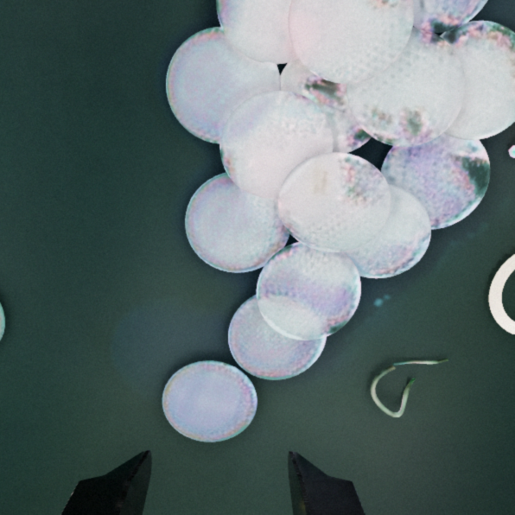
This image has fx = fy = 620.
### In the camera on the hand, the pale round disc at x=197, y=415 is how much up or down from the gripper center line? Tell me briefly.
Should be 6mm up.

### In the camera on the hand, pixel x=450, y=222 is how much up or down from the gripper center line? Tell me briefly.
Should be 72mm up.

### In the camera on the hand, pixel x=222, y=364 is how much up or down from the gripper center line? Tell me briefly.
Should be 24mm up.

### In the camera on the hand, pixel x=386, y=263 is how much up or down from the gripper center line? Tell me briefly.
Should be 59mm up.

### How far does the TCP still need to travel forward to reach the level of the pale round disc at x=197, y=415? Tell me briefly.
21mm along the approach axis.

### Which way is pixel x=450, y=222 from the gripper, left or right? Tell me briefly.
Going by the photo, right.

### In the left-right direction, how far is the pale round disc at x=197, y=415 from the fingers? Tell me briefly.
8mm to the left, roughly.

